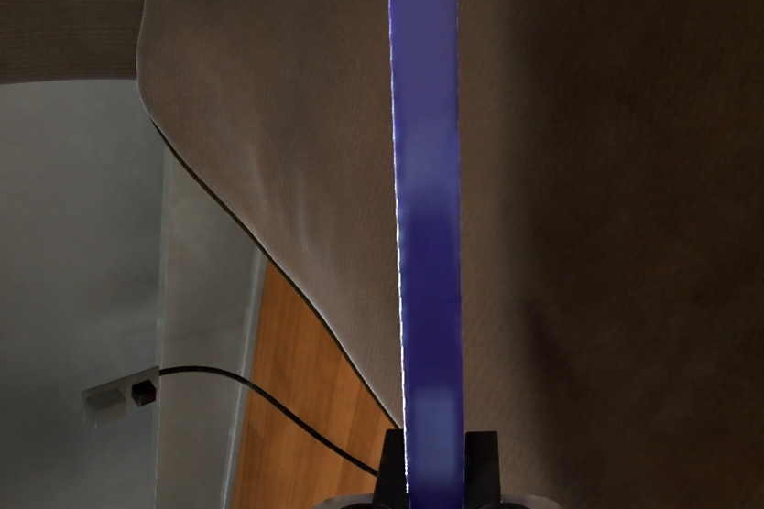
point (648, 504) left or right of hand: Right
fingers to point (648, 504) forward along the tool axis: 8.4 cm
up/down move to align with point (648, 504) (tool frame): 5.5 cm down
